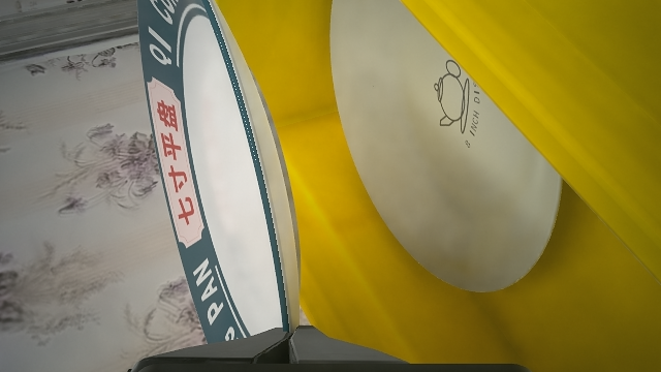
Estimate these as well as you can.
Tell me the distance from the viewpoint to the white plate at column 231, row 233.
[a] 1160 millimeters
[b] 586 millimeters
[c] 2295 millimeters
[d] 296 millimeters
[d]
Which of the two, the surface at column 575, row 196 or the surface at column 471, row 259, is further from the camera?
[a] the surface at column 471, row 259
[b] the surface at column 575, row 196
[a]
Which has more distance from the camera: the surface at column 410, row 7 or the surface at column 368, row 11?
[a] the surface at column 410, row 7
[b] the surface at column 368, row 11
[b]
